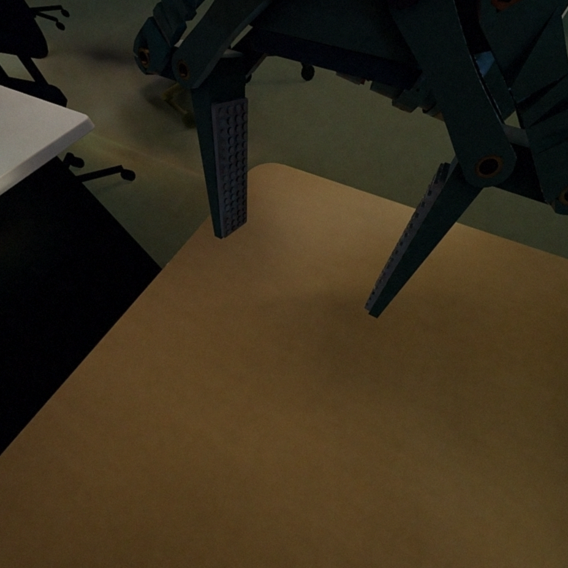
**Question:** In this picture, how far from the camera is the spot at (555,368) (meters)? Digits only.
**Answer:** 0.239

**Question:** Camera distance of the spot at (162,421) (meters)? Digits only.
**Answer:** 0.243

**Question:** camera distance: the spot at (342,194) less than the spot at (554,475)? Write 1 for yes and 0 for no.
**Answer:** 0

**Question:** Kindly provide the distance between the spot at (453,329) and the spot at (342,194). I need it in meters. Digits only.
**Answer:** 0.221

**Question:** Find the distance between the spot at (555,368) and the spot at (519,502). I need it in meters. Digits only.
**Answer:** 0.125

